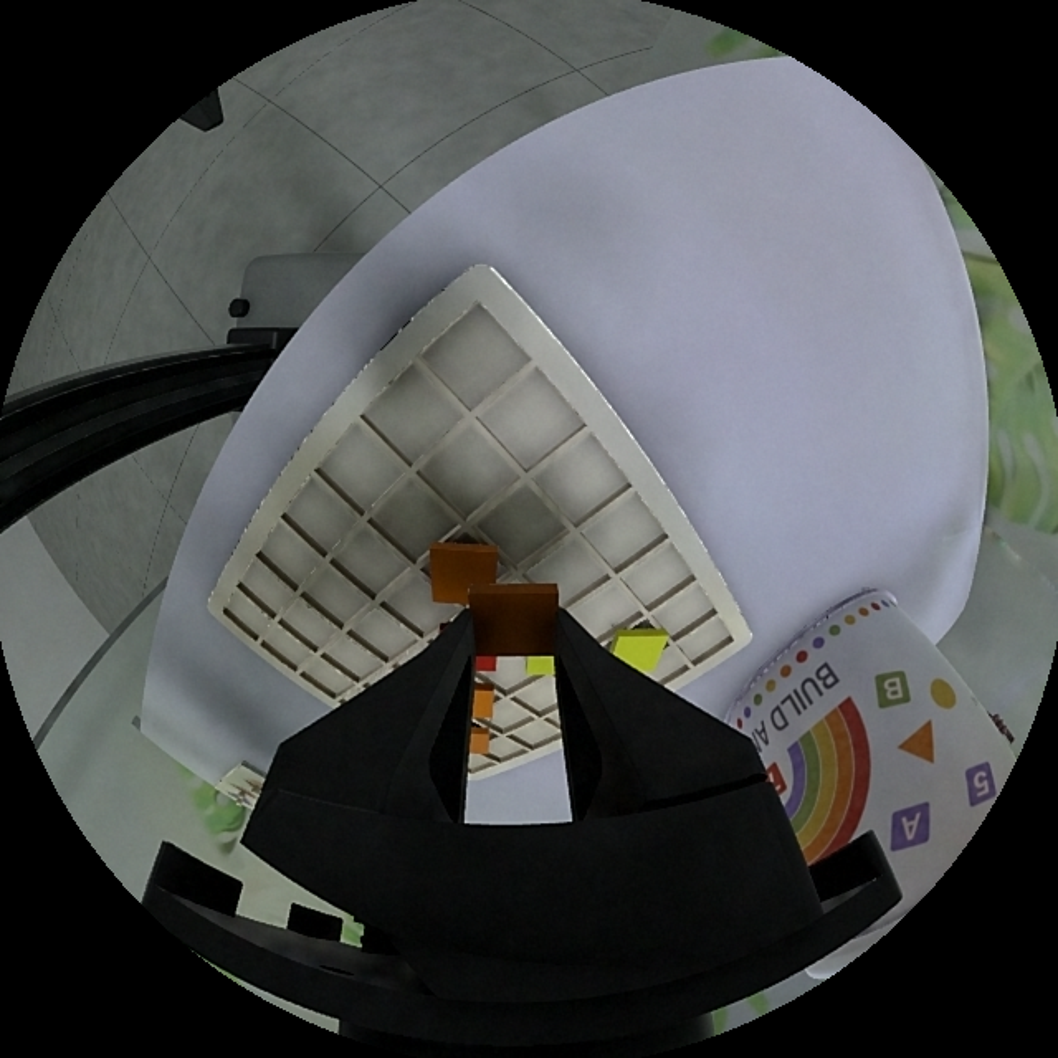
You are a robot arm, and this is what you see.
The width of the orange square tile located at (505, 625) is 1.0 inches.
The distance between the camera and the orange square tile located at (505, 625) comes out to 4.3 inches.
